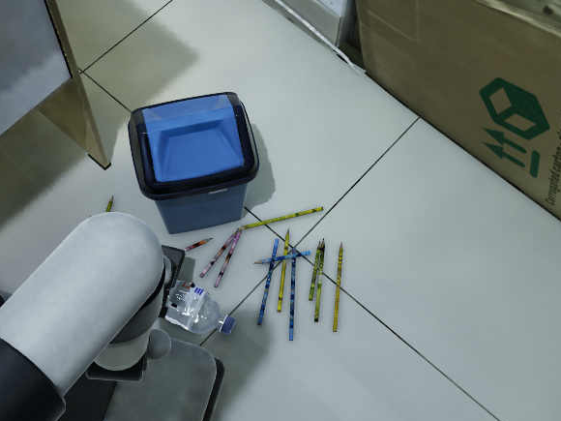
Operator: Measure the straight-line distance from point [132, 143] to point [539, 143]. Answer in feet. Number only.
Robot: 2.4
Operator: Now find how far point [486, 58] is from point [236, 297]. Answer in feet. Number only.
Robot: 2.1
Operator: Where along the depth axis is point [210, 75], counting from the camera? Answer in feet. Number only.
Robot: 5.4
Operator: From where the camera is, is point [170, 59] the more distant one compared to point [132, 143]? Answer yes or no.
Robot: yes
